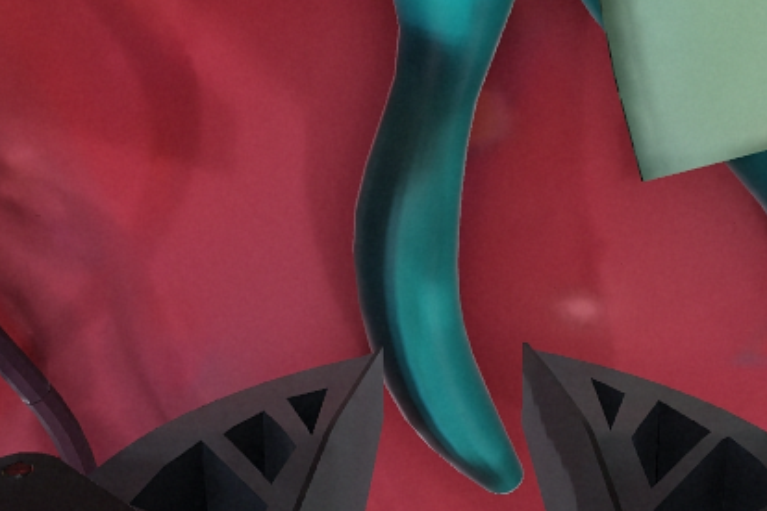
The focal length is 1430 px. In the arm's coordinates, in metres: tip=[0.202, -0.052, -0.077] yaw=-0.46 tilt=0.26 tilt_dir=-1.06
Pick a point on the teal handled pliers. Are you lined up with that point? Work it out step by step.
Teal handled pliers: at (425, 350)
Where the gripper would land: (434, 289)
Gap right in the picture: about -0.001 m
Gap up in the picture: about -0.009 m
Picture right, in the arm's axes = (cos(yaw), sin(yaw)) = (cos(-0.46), sin(-0.46)) = (0.896, -0.444)
Picture up, in the arm's axes = (-sin(yaw), cos(yaw)) = (0.444, 0.896)
Move = gap right * picture right + gap up * picture up = -0.001 * (0.896, -0.444) + (-0.009) * (0.444, 0.896) = (-0.005, -0.008) m
New position = tip + move = (0.202, -0.052) + (-0.005, -0.008) = (0.197, -0.060) m
Distance to move = sqrt((-0.005)^2 + (-0.008)^2) = 0.009 m
Lined up (within 0.02 m)? 0.009 < 0.02, so yes
